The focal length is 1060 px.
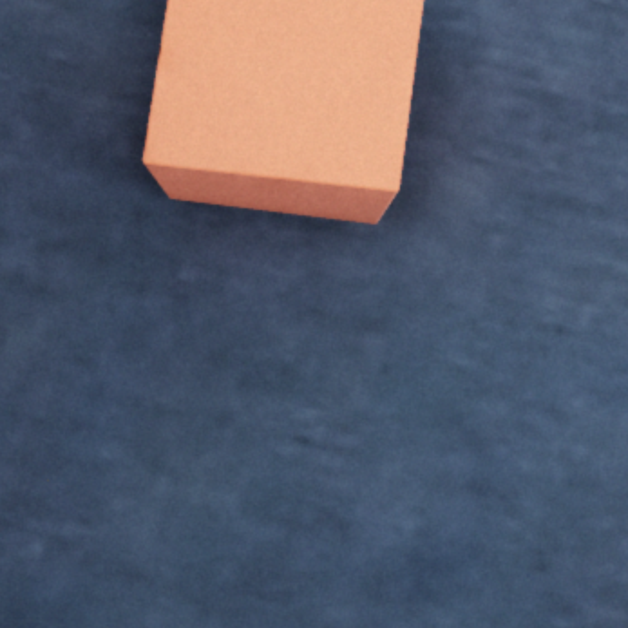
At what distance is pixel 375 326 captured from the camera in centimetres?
17.6

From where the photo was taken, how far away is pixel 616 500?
0.175 metres

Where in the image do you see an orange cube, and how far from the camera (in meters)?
(323, 37), 0.142 meters

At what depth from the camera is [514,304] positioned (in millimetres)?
176

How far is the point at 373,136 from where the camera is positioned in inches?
5.59

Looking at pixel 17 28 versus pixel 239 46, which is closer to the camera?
pixel 239 46

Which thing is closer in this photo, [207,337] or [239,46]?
[239,46]

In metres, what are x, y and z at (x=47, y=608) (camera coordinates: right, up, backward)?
(-0.042, -0.046, -0.173)

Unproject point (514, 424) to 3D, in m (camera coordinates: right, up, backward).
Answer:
(0.033, -0.018, -0.176)

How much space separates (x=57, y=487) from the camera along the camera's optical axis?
0.570ft

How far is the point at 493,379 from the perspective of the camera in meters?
0.176

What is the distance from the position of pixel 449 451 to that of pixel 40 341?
0.226 feet

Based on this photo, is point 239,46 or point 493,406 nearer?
point 239,46

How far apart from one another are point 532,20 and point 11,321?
101 millimetres

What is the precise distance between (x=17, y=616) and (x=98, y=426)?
0.032 m

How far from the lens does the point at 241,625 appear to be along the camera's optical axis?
0.173 m

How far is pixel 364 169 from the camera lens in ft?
0.465

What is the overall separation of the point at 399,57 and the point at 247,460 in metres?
0.070
